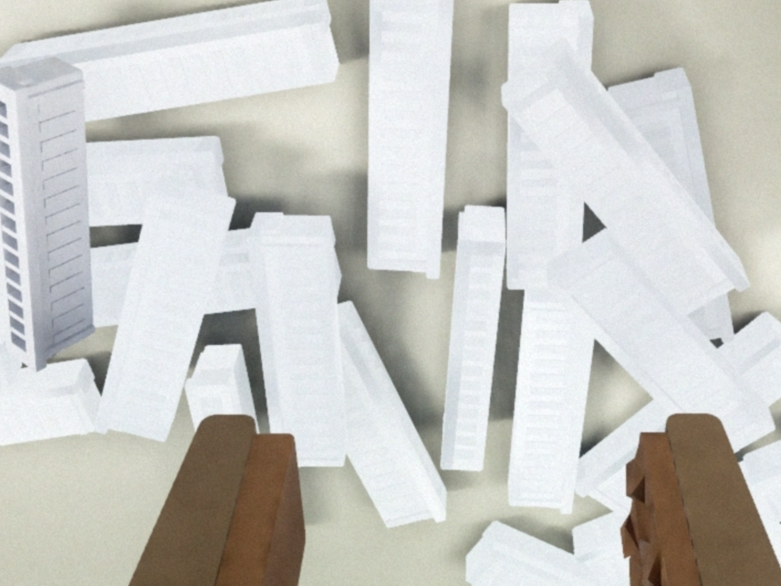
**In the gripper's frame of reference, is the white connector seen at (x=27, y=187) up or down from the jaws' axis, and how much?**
The TCP, moving up or down in the gripper's own frame to center on the white connector seen at (x=27, y=187), needs to go 1.6 cm up.

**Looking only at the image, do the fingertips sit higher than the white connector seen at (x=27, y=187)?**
No.

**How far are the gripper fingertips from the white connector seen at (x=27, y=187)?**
The white connector seen at (x=27, y=187) is 4.7 cm away.

